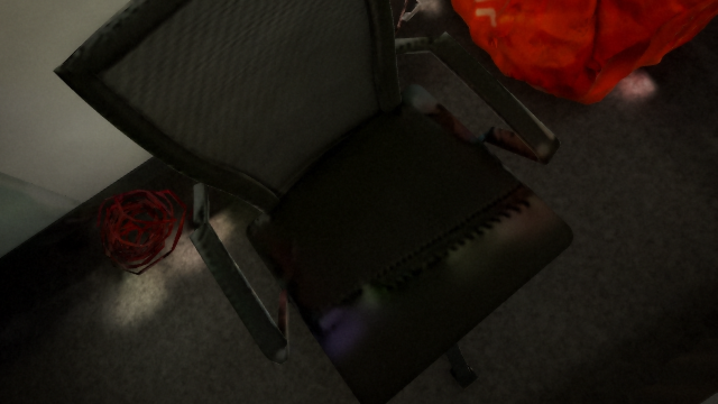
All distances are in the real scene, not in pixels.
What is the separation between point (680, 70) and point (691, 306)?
67.3 centimetres

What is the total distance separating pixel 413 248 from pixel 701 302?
2.674 feet

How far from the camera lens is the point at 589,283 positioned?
122.9cm

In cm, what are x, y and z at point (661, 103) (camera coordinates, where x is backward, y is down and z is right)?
(-132.6, -27.9, 86.0)

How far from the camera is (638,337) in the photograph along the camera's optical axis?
1.169m

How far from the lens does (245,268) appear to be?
4.756 ft

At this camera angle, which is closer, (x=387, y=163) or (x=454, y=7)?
(x=387, y=163)

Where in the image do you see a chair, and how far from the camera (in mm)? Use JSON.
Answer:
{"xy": [403, 287], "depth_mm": 874}

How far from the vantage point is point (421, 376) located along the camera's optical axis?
125.1 centimetres

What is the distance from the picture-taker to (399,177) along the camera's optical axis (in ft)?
3.083

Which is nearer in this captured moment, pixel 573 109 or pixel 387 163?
pixel 387 163

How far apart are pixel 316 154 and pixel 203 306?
28.48 inches

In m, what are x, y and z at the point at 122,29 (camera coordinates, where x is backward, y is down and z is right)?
(-0.593, -0.219, -0.301)

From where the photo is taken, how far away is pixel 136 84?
2.094 feet

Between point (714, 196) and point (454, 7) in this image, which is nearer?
point (714, 196)

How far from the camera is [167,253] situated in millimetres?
1494

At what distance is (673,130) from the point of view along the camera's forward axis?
129.7cm

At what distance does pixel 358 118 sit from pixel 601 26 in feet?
2.055
